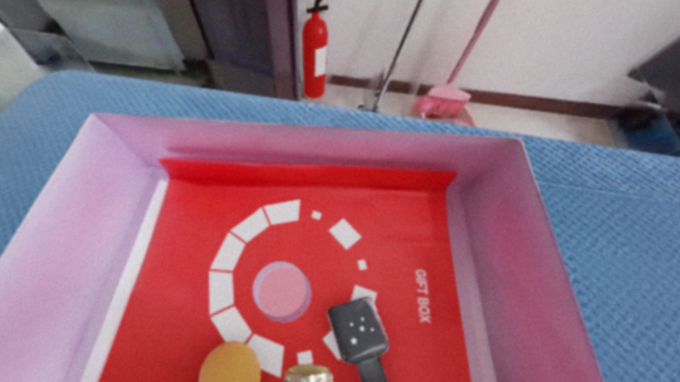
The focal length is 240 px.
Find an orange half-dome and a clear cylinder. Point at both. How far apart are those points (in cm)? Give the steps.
Orange half-dome: pixel (219, 381), depth ≈ 15.2 cm
Clear cylinder: pixel (278, 288), depth ≈ 15.8 cm
Offset in the image plane ≈ 6.9 cm
Depth offset = 15.8 − 15.2 = 0.6 cm
Distance = √(offset in the image plane² + depth offset²) = √(6.9² + 0.6²) = 6.9 cm
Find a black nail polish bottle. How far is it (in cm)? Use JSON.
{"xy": [365, 349], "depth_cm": 15.6}
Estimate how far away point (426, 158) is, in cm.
19.5
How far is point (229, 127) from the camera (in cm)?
18.1
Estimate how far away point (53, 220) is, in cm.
16.0
